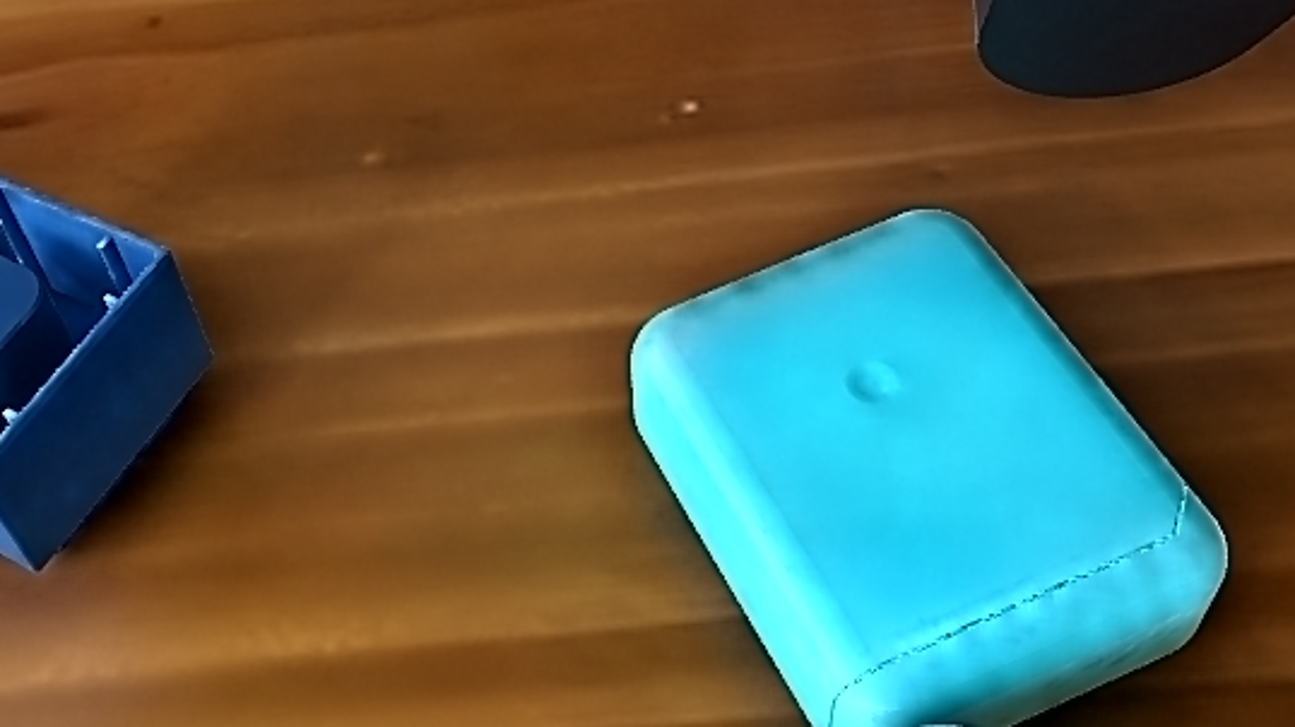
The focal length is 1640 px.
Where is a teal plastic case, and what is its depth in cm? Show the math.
Location: (913, 509)
Endpoints: (797, 255), (1060, 702)
Size in pixels = sqrt((1060 - 797)^2 + (702 - 255)^2) = 519 px
Physical size ≈ 5.0 cm
Distance = focal length * physical size / size in pixels = 1640 * 5.0 / 519 = 15.8 cm
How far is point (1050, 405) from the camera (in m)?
0.153
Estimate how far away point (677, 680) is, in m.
0.162
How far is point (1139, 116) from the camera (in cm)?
19.6
